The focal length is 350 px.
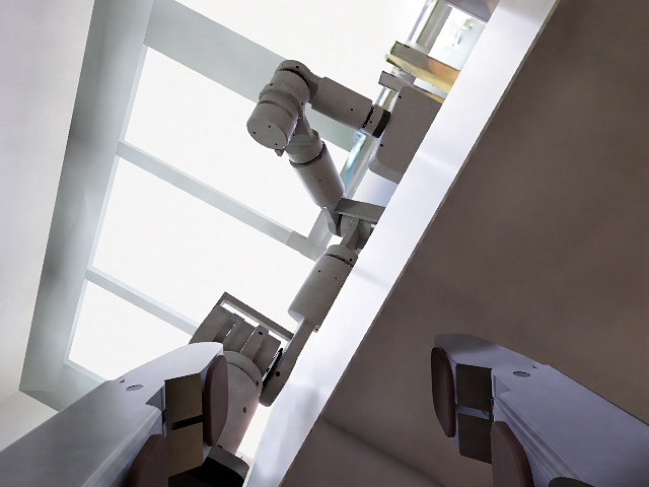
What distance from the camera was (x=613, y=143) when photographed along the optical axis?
0.224 metres

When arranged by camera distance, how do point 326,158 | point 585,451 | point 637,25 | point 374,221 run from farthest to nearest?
point 374,221
point 326,158
point 637,25
point 585,451

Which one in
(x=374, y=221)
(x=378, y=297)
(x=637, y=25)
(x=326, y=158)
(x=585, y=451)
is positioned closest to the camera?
(x=585, y=451)

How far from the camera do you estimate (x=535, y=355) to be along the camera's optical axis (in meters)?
0.244

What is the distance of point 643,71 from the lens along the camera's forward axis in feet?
0.713

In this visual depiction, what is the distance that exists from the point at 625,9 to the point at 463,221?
0.517 feet

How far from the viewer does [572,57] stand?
0.219m

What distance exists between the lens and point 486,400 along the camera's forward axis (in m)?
0.121

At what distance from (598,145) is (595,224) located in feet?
0.166

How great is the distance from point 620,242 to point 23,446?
30.5 cm

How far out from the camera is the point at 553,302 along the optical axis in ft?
0.782

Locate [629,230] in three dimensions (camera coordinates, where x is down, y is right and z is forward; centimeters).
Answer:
(-0.8, 19.9, 22.9)

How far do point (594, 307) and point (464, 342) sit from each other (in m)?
0.146

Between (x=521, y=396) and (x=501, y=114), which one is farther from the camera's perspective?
(x=501, y=114)

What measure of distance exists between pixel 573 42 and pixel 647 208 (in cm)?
11.6

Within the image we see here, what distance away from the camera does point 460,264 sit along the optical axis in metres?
0.240

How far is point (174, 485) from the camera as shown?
0.328m

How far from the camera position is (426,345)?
0.816 ft

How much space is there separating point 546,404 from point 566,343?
7.48 inches

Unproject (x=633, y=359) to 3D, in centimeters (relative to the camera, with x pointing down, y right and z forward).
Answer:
(7.9, 21.0, 23.9)

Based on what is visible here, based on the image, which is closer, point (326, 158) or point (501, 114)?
point (501, 114)

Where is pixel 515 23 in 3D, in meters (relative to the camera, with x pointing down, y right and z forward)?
(-0.089, 0.078, 0.143)

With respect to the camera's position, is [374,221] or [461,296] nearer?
[461,296]
